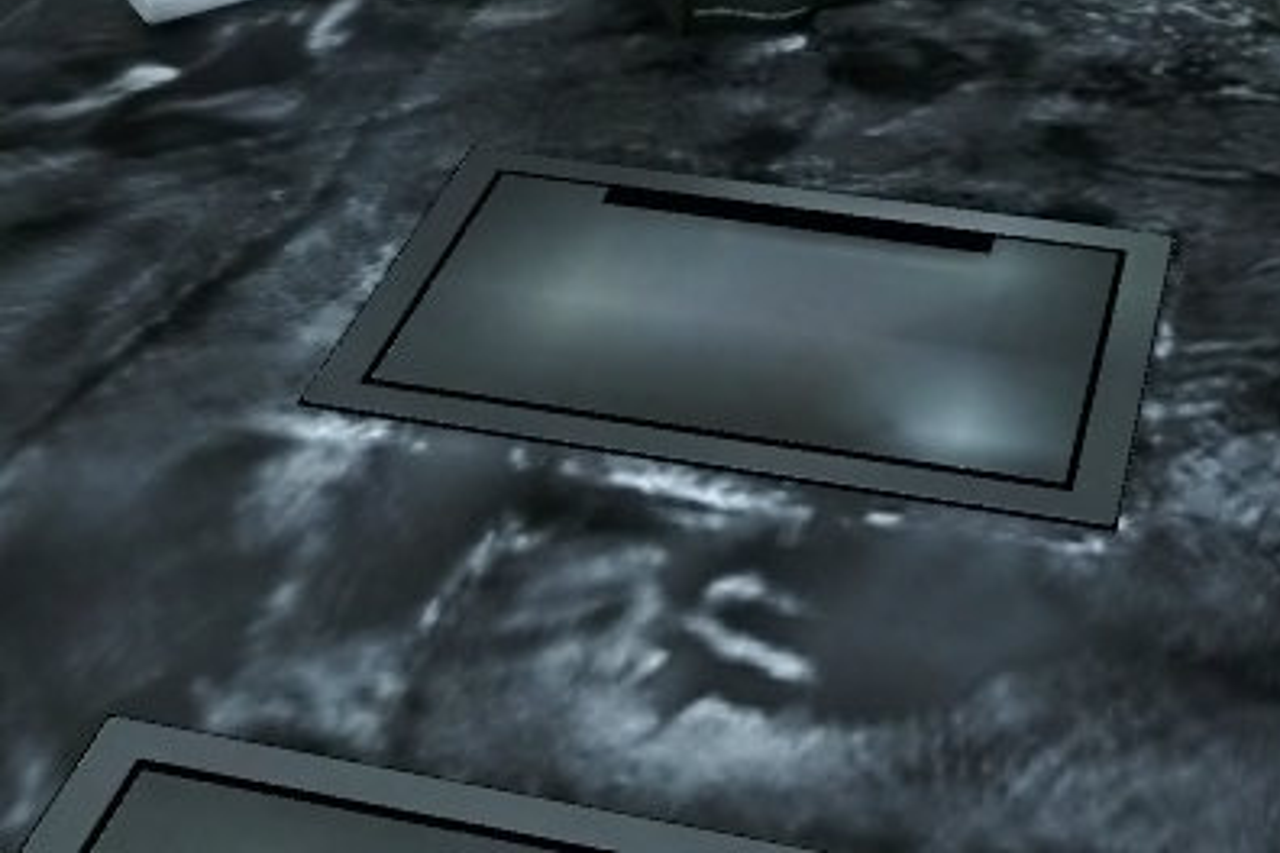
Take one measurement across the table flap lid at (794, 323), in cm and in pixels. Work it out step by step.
Actual size: about 19.2 cm
Edges: (443, 270), (1092, 368)
Apparent size = sqrt((1092 - 443)^2 + (368 - 270)^2) = 656 px
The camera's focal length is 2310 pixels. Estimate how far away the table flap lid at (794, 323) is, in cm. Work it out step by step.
Depth = focal length * actual size / apparent size = 2310 * 19.2 / 656 = 67.6 cm
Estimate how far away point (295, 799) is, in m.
0.511
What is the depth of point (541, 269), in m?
0.680
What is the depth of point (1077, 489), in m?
0.596
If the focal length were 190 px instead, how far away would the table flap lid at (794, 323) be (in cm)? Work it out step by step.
Depth = focal length * actual size / apparent size = 190 * 19.2 / 656 = 5.6 cm
